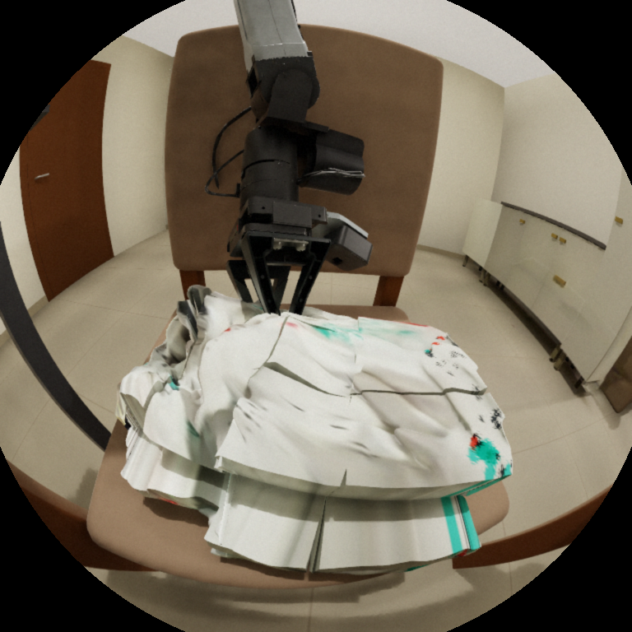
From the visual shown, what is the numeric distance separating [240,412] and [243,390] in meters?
0.017

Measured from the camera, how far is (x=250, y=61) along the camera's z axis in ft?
0.406

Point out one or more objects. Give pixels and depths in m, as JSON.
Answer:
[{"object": "white patterned garment", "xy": [347, 410], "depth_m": 0.129}]

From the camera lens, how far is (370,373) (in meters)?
0.149

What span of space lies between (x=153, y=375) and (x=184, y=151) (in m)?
0.310

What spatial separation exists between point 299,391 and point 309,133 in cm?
25.0

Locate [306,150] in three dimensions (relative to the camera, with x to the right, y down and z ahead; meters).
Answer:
(-0.010, -0.171, 0.202)

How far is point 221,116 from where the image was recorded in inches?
8.81

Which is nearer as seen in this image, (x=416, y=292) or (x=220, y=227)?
(x=220, y=227)

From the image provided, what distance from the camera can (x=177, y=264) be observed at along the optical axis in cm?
34.2

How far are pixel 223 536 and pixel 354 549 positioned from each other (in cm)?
7.6

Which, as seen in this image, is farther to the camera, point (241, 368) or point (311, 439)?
point (241, 368)

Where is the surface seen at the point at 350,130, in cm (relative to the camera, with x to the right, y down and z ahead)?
(4.9, -26.1, 25.7)

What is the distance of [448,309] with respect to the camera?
1458 millimetres

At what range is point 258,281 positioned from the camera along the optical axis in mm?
159

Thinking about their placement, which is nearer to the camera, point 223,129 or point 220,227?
point 223,129

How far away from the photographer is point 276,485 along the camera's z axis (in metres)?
0.124

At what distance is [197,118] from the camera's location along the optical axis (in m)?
0.217
